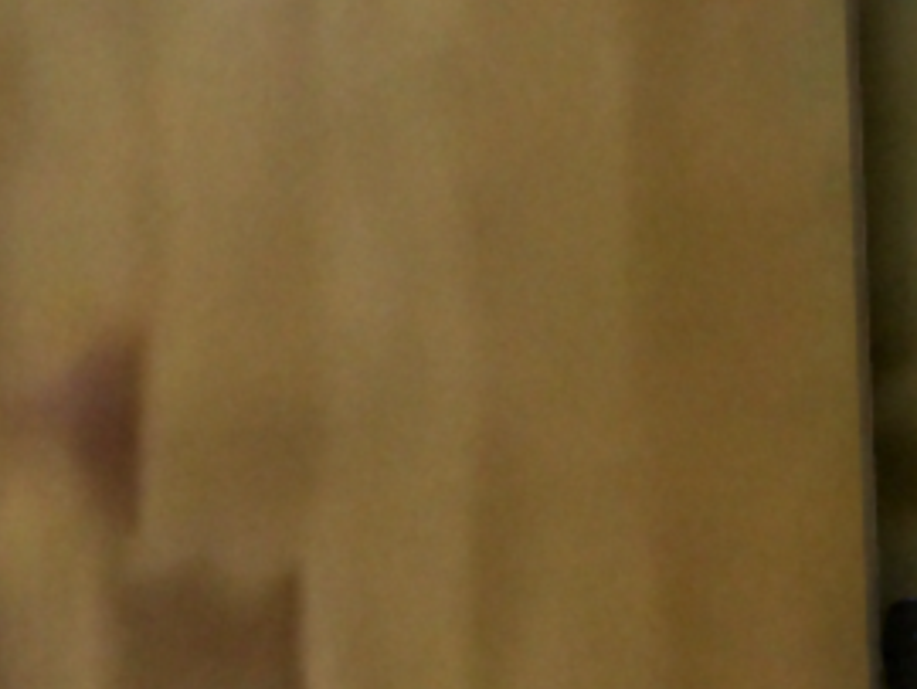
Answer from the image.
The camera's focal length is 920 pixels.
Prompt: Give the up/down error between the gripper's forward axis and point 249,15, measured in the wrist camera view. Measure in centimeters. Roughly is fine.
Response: up 6 cm

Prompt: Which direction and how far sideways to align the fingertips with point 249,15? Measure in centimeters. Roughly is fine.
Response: left 2 cm

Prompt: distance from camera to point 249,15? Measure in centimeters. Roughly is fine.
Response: roughly 11 cm

